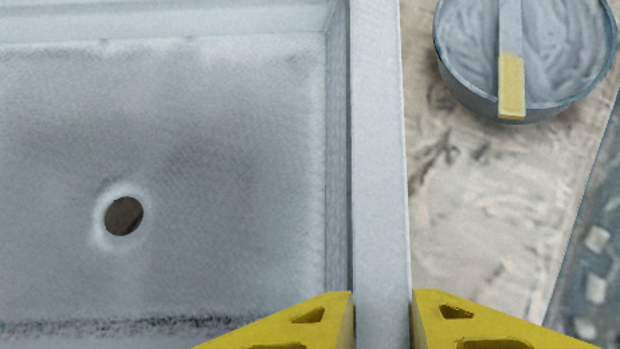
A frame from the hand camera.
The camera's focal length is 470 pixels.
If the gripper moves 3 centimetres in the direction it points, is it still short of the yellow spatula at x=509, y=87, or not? Yes.
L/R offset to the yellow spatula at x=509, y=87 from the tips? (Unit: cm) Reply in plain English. Compared with the fingertips, the yellow spatula at x=509, y=87 sits off to the side by 4.0 centimetres to the right.
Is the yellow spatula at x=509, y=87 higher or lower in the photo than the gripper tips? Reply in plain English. The yellow spatula at x=509, y=87 is higher in the photo.
